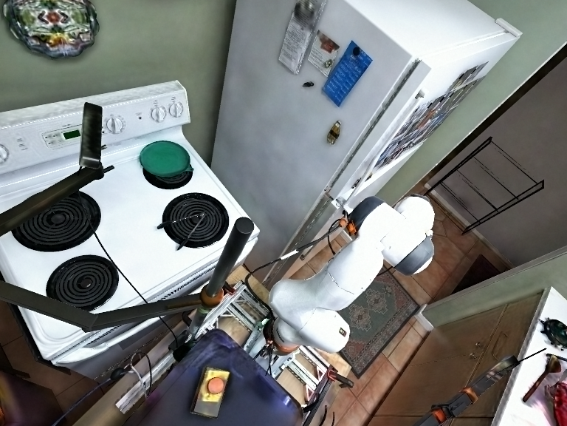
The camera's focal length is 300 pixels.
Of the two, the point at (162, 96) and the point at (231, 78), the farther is the point at (231, 78).
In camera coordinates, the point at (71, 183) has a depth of 653 mm.
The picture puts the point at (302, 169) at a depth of 1191 mm.
